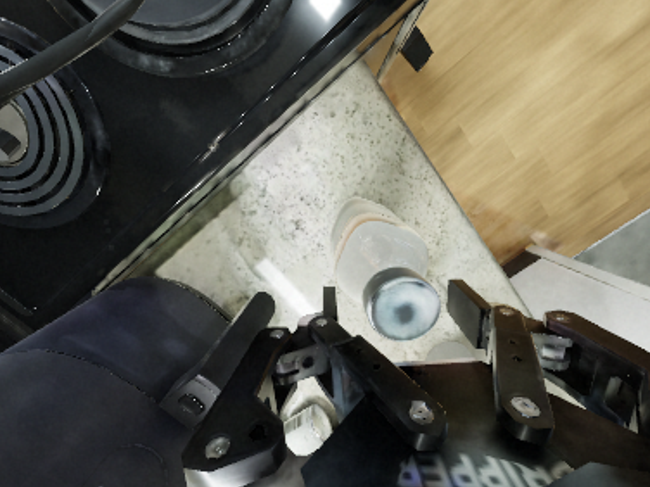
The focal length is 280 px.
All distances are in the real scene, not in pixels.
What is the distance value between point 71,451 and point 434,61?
132.7cm

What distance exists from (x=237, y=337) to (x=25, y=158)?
0.252 m

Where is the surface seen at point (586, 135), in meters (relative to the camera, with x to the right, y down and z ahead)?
(1.068, -0.433, 1.110)

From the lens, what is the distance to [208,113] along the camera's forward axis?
271mm

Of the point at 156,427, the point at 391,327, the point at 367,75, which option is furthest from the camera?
the point at 367,75

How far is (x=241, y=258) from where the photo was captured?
359 millimetres

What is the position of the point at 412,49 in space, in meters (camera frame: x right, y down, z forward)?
(0.291, -0.632, 0.938)

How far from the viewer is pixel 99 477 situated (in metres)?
0.172

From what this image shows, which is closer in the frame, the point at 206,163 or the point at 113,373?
the point at 113,373

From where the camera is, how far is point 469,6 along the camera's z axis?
40.07 inches

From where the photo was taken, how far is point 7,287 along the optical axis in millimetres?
317

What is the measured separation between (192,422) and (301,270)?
0.190 m

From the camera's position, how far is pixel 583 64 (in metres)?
1.050

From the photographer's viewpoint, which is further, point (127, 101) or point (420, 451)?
point (127, 101)

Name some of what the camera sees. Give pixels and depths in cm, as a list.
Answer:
- bottle (358,258): 18.0 cm

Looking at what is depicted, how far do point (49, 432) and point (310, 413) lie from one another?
285 millimetres

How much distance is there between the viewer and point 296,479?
0.211 ft

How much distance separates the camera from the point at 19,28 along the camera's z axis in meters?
0.255
